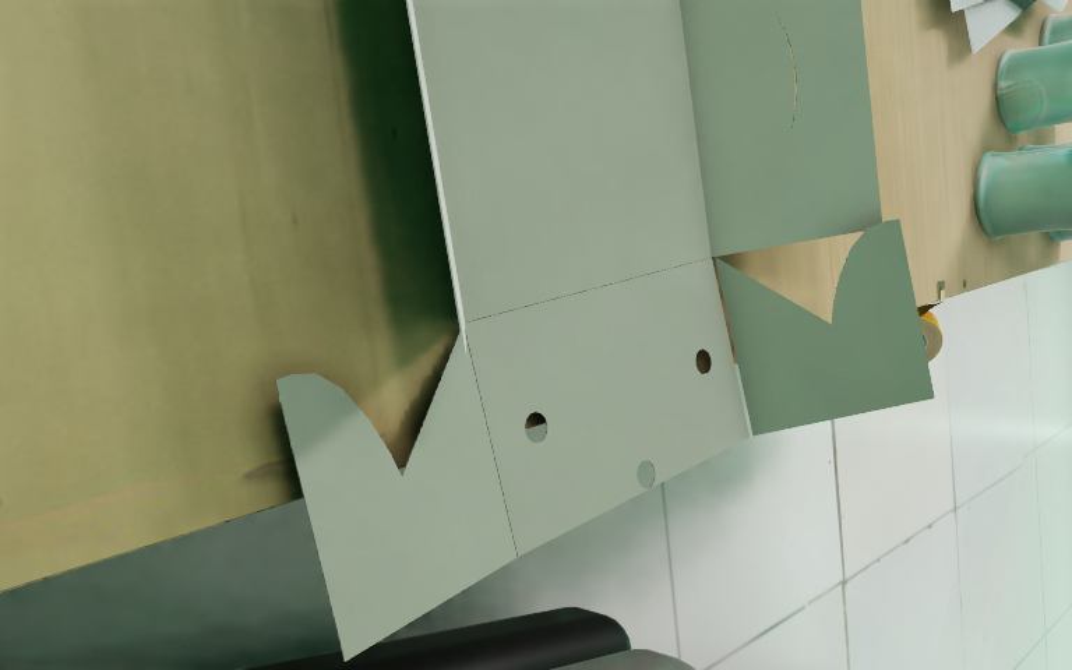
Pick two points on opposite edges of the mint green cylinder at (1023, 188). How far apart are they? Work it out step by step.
Actual size: about 4.5 cm
Endpoints: (1021, 151), (1027, 232)
Apparent size = sqrt((1027 - 1021)^2 + (232 - 151)^2) = 81 px
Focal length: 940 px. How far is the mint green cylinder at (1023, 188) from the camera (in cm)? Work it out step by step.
Depth = focal length * actual size / apparent size = 940 * 4.5 / 81 = 52.2 cm
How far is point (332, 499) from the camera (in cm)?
22.1
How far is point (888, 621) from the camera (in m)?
1.126
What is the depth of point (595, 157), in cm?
30.5
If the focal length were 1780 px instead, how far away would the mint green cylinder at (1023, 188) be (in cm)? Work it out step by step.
Depth = focal length * actual size / apparent size = 1780 * 4.5 / 81 = 98.9 cm
